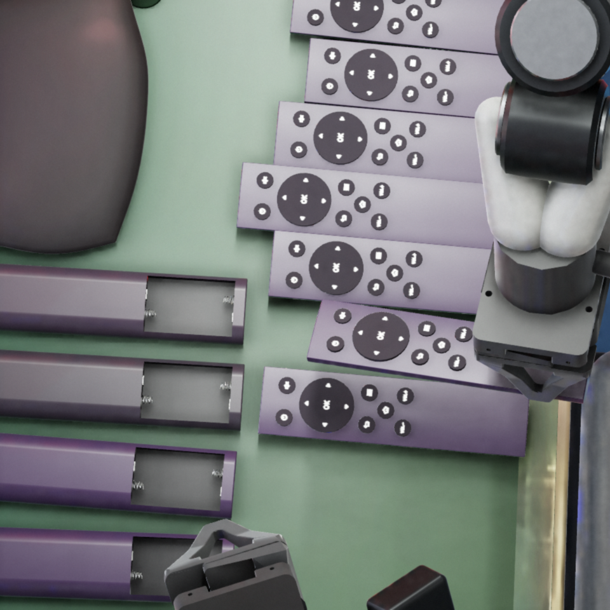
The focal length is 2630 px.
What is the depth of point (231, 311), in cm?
166.1
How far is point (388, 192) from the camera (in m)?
1.668
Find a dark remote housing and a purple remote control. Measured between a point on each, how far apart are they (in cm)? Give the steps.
Dark remote housing: pixel (24, 392), depth ≈ 163.4 cm
Purple remote control: pixel (424, 359), depth ≈ 156.3 cm
Gap in the image plane ≈ 24.9 cm
Depth gap = 163.4 - 156.3 = 7.1 cm
Distance = √(gap in the image plane² + depth gap²) = √(24.9² + 7.1²) = 25.9 cm
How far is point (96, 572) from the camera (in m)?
1.615
